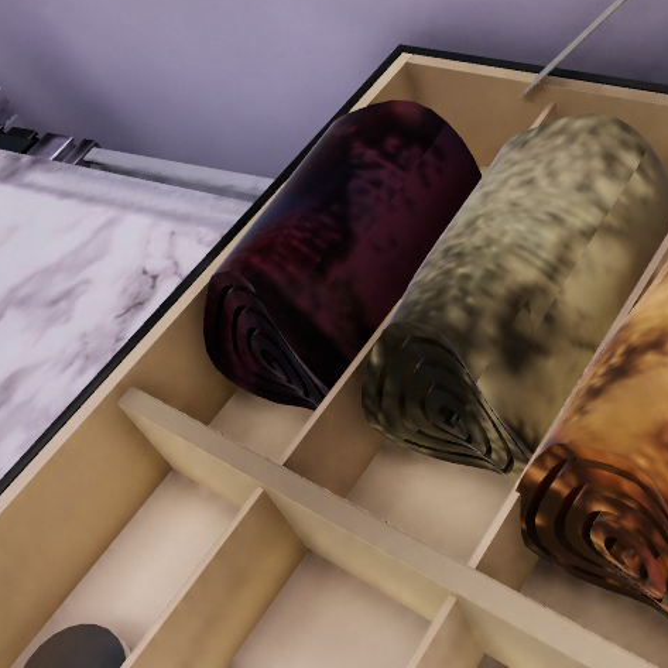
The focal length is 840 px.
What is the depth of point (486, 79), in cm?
29.1
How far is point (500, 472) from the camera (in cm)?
23.7
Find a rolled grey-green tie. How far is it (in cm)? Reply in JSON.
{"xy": [576, 246], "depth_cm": 21.4}
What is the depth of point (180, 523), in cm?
26.1
